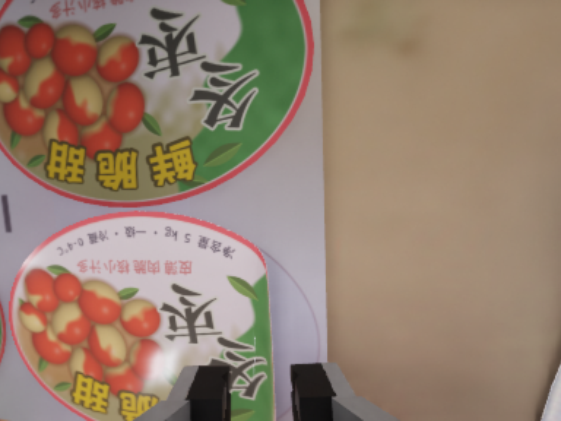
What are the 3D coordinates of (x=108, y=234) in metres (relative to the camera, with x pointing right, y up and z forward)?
(-0.085, -0.012, 0.101)

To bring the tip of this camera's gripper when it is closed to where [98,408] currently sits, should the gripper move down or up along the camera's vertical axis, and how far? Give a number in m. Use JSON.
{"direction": "down", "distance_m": 0.047}

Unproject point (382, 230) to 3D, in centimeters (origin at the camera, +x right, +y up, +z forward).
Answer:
(3.9, -0.8, 10.0)

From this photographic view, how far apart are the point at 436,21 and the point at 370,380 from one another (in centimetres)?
14.3

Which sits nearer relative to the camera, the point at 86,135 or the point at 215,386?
the point at 215,386

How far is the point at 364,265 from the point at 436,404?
64 mm

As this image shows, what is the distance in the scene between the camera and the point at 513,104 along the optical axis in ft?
0.310

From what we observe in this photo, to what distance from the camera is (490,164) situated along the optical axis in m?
0.096

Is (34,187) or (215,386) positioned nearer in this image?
(215,386)

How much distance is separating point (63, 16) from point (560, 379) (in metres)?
0.251

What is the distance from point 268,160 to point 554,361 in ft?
0.433

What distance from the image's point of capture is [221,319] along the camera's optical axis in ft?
0.337

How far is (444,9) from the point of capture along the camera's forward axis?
3.63 inches

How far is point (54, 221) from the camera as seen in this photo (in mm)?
103

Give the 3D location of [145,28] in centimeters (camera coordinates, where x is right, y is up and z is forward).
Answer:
(-6.0, 7.9, 9.2)

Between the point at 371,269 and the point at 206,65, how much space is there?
109 mm

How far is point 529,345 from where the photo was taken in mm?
102

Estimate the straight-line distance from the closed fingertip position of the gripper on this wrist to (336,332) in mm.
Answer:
41

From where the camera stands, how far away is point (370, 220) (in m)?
0.100

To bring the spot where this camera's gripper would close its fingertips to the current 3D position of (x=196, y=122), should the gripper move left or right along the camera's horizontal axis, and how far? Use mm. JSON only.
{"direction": "left", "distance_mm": 30}

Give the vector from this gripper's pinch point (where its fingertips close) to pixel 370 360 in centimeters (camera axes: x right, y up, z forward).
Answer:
(4.4, -0.6, 2.8)

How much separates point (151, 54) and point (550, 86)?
150 millimetres

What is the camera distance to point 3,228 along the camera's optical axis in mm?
104

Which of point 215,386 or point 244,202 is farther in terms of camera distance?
point 244,202

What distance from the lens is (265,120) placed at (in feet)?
0.309
